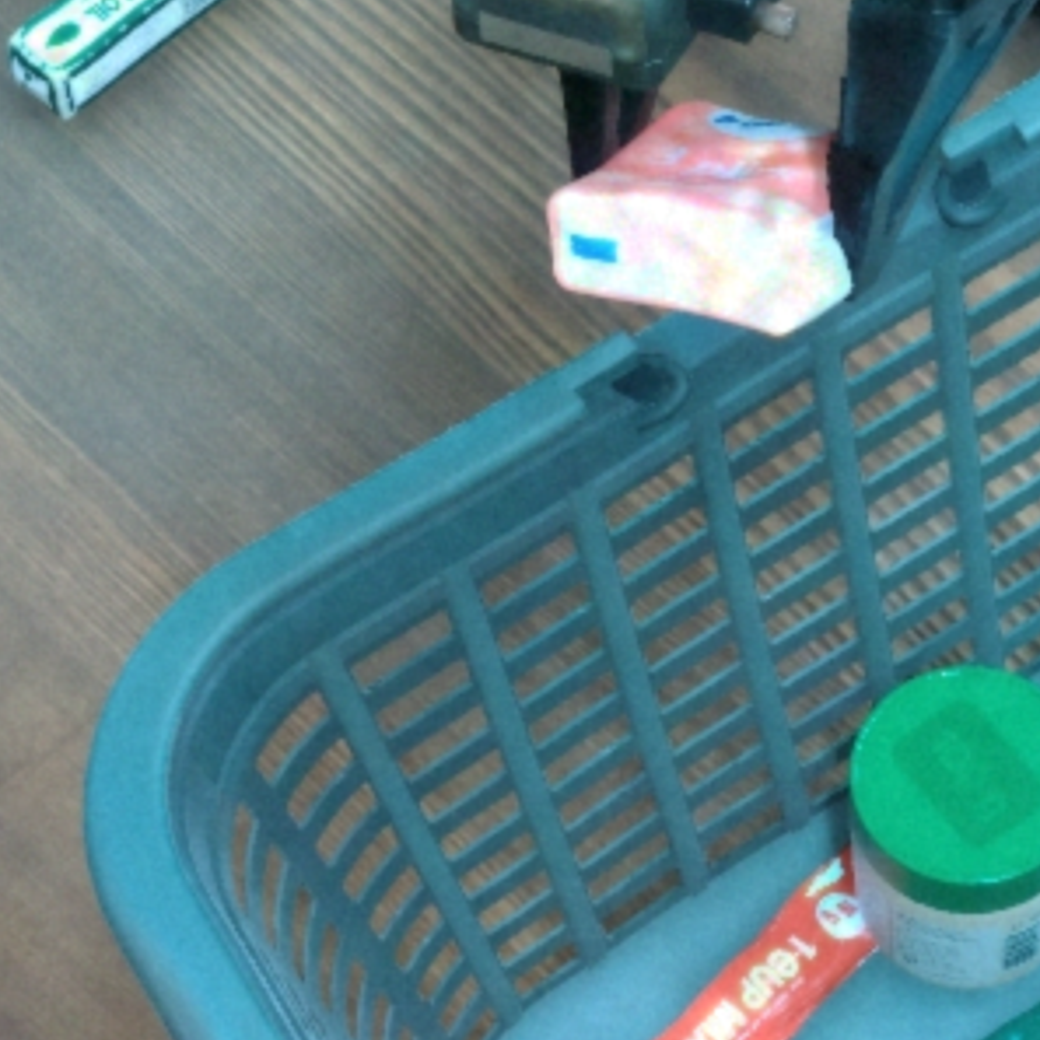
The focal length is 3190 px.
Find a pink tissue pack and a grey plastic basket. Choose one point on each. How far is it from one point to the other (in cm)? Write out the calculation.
Pink tissue pack: at (684, 208), depth ~ 63.1 cm
Grey plastic basket: at (365, 551), depth ~ 74.7 cm
Offset in the image plane ~ 9.9 cm
Depth offset = 74.7 - 63.1 = 11.6 cm
Straight-line distance = sqrt(offset in the image plane**2 + depth offset**2) = sqrt(9.9**2 + 11.6**2) = 15.3 cm
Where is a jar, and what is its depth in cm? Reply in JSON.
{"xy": [971, 940], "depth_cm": 89.8}
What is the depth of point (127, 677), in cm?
72.9
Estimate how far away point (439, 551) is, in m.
0.757
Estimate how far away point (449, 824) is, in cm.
84.1
